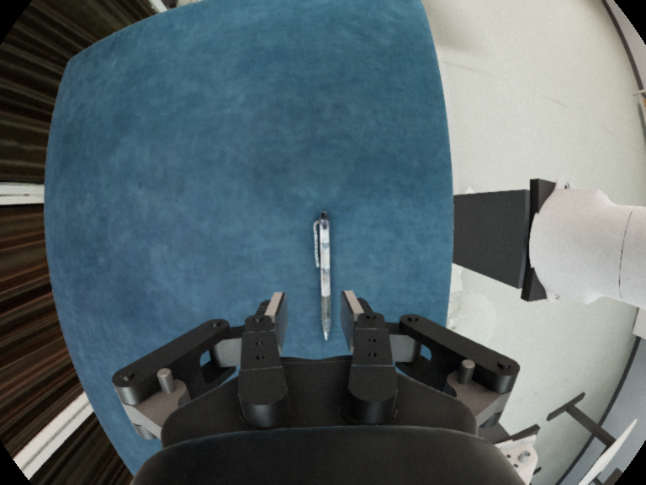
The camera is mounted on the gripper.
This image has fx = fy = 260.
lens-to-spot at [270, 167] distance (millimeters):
260
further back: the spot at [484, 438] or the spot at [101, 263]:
spot at [484, 438]
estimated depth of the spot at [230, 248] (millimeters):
268
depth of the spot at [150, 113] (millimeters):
244
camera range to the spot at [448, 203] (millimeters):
273
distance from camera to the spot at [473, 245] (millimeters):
416
